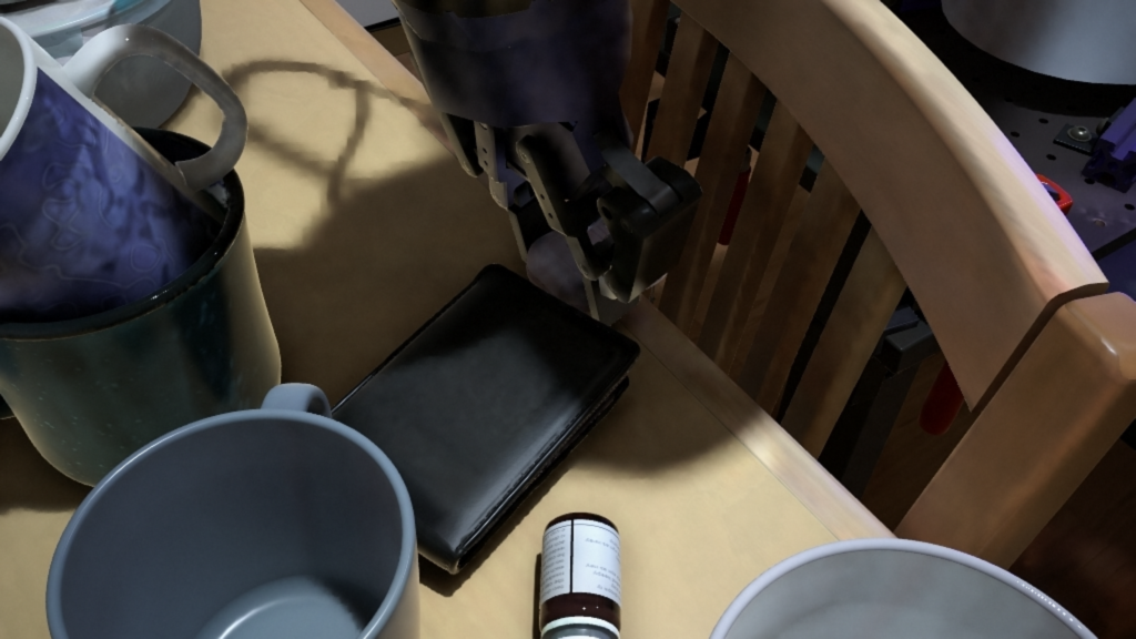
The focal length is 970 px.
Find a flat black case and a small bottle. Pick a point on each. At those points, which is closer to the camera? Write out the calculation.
Flat black case: at (515, 404), depth ≈ 34.8 cm
Small bottle: at (570, 540), depth ≈ 31.6 cm
Comparison: 31.6 < 34.8
Answer: small bottle
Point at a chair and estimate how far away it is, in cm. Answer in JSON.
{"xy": [997, 277], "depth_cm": 31.8}
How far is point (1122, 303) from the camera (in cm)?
29.5
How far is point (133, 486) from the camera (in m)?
0.262
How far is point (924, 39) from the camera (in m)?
0.633
